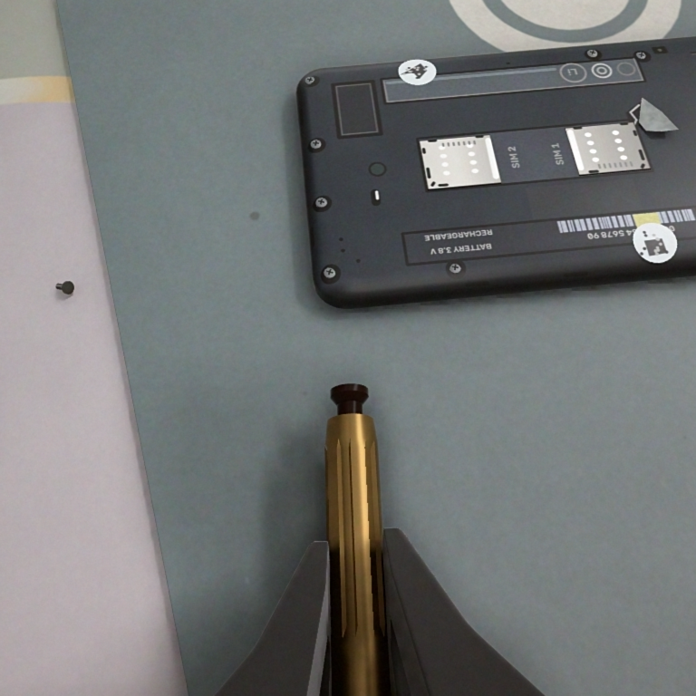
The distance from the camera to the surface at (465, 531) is 127 millimeters.
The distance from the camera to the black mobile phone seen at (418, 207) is 150 millimeters.
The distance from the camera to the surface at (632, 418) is 137 millimeters.
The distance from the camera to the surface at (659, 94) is 163 millimeters.
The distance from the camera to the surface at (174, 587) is 124 millimeters.
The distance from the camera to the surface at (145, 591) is 126 millimeters.
